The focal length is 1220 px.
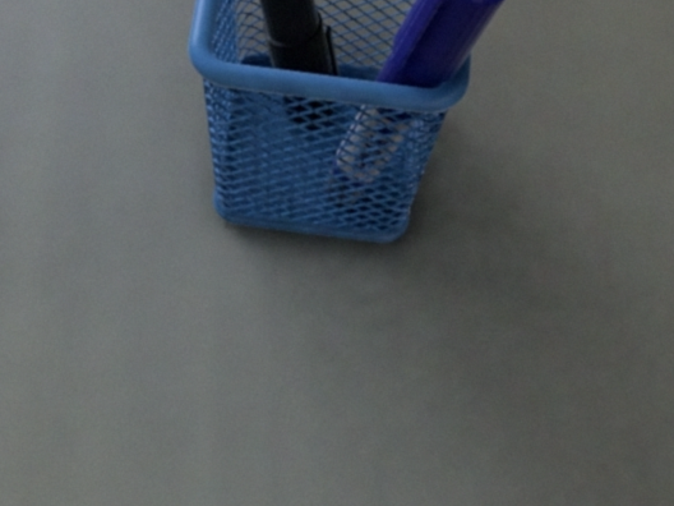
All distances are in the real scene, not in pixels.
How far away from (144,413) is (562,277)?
15.1 centimetres

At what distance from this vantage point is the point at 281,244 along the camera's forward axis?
0.42 m

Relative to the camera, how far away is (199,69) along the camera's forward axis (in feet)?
1.10

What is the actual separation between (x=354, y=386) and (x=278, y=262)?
51 mm

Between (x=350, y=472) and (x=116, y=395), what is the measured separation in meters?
0.08

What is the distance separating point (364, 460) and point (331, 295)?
0.193 ft

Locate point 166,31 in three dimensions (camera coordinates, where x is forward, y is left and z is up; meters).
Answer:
(0.457, 0.063, 0.082)

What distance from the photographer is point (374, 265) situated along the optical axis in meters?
0.42

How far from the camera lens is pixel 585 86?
1.513 feet

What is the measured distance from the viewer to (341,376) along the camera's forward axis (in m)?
0.41

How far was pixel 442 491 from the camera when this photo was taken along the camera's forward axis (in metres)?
0.39

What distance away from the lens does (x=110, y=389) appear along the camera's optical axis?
0.40m

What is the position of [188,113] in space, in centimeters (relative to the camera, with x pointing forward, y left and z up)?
(44.3, 5.4, 5.0)

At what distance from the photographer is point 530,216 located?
0.44 metres

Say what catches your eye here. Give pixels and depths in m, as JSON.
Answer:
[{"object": "blue mesh pen holder", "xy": [284, 156], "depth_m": 0.434}]
